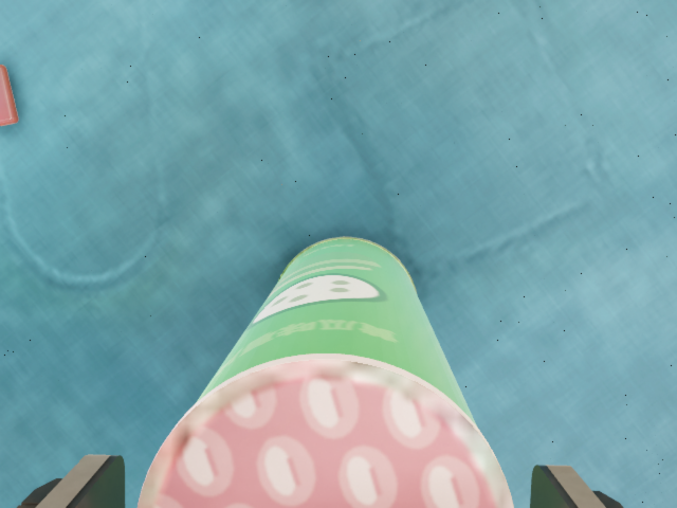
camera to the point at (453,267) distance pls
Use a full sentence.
From the viewpoint of this photo, the point at (453,267) is 0.315 metres away.
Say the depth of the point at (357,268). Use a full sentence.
The distance from the camera to the point at (357,268) comes out to 0.226 metres.
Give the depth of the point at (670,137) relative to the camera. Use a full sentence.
Looking through the camera, the point at (670,137) is about 0.308 metres away.
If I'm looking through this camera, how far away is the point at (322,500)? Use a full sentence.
The estimated depth of the point at (322,500) from the camera is 0.119 metres.
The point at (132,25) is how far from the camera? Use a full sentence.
Seen from the camera, the point at (132,25) lies at a depth of 0.306 metres.
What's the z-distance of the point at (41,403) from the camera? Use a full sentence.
The camera is separated from the point at (41,403) by 0.324 metres.
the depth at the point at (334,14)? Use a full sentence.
In camera coordinates, the point at (334,14) has a depth of 0.305 metres.
